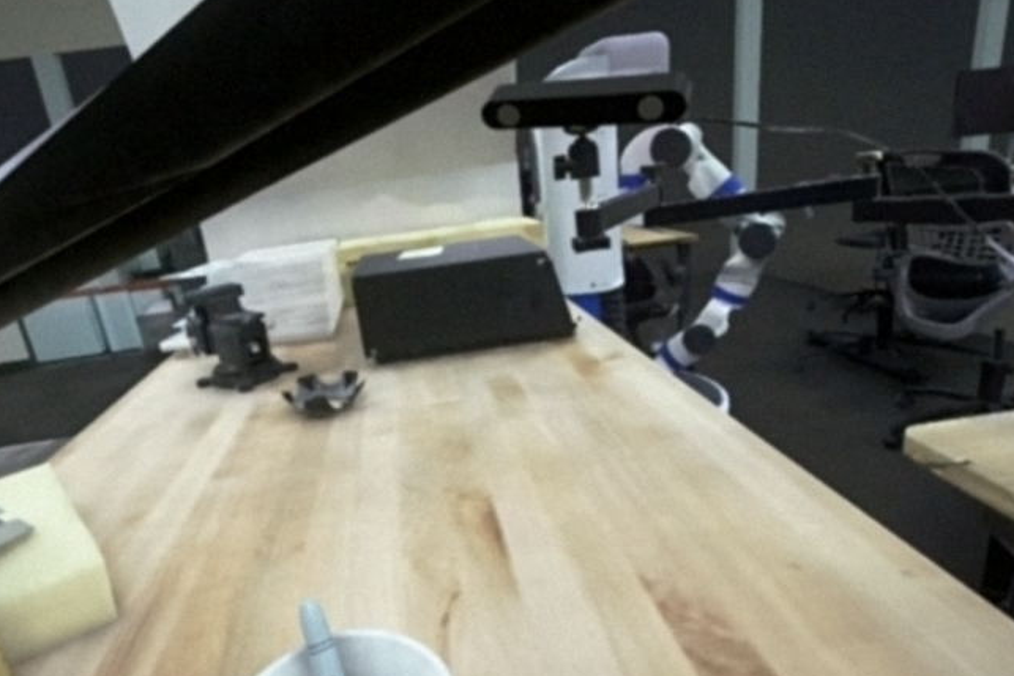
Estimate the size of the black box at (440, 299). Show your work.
Physical span ~ 32.3 cm
Edges: (356, 312), (559, 283)
Span in pixels = sqrt((559 - 356)**2 + (312 - 283)**2) = 205 px
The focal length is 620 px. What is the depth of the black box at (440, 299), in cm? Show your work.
Distance = focal length * physical span / span in pixels = 620 * 32.3 / 205 = 97.7 cm
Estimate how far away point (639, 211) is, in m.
0.680
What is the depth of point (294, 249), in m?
1.483
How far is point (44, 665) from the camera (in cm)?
43.4
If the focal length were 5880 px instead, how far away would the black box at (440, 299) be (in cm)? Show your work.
Distance = focal length * physical span / span in pixels = 5880 * 32.3 / 205 = 926.5 cm
